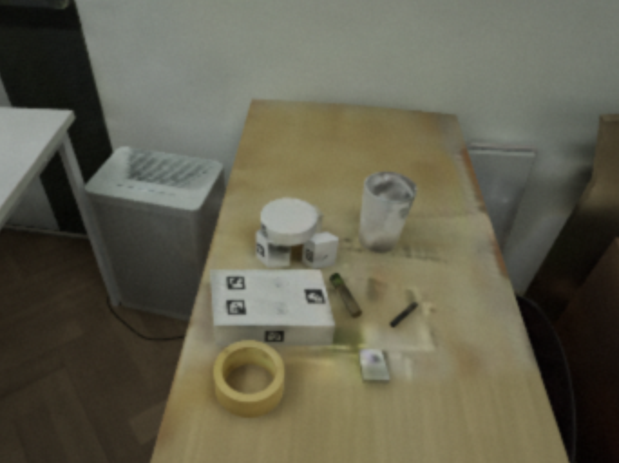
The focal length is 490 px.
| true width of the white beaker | 79 millimetres. |
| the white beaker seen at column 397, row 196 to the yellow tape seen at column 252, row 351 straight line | 409 millimetres. |
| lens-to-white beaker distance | 902 millimetres. |
